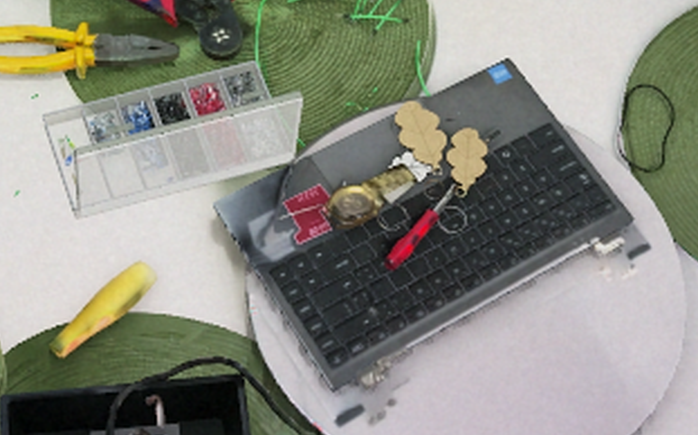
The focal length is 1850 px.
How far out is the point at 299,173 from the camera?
1715 mm

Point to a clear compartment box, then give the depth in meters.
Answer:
[200, 164], 1.690 meters

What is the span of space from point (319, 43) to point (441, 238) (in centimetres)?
27.0

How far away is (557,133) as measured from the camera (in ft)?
5.791

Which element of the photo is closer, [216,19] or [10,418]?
[10,418]

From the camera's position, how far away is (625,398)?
5.419 ft

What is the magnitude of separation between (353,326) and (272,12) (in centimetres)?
38.1

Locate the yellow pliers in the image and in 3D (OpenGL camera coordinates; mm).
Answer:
(77, 54), at (-262, 157, -1779)

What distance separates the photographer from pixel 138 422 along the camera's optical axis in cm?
161.4

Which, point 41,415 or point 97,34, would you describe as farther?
point 97,34

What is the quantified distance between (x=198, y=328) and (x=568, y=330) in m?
0.336

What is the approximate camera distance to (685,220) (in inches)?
70.09

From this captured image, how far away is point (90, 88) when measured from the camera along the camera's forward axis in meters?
1.796

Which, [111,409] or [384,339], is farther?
[384,339]

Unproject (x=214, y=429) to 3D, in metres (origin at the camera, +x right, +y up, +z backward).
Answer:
(-0.118, -0.186, -1.623)

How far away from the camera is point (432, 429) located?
161.9 cm

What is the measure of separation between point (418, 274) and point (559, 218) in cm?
14.9

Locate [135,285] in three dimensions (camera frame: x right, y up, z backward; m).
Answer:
(-0.193, -0.062, -1.672)

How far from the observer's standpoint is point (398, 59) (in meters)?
1.846
